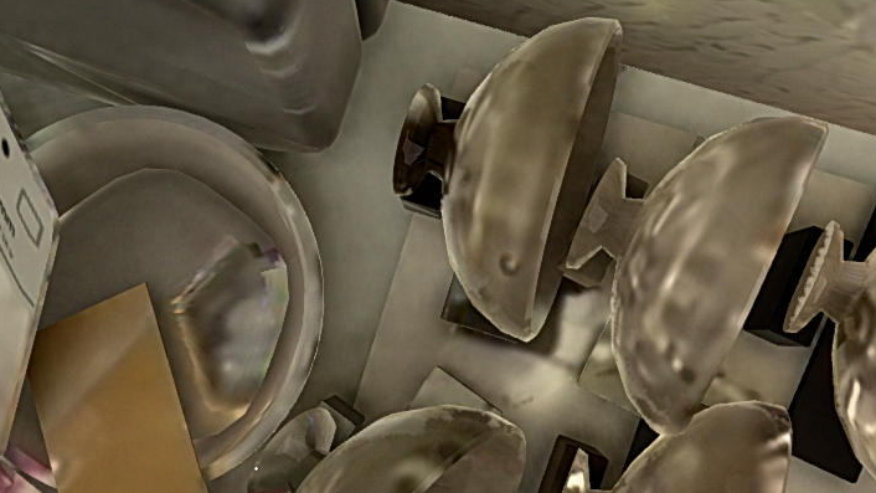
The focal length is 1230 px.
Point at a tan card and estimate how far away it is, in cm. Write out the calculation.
Location: (104, 438)
Edges: (43, 437), (179, 398)
Size in pixels = sqrt((179 - 43)^2 + (437 - 398)^2) = 141 px
True size ≈ 4.4 cm
Distance from the camera = focal length * true size / size in pixels = 1230 * 4.4 / 141 = 38.4 cm
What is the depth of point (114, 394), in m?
0.38
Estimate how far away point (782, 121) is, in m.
0.34
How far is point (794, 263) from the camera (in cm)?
38.5
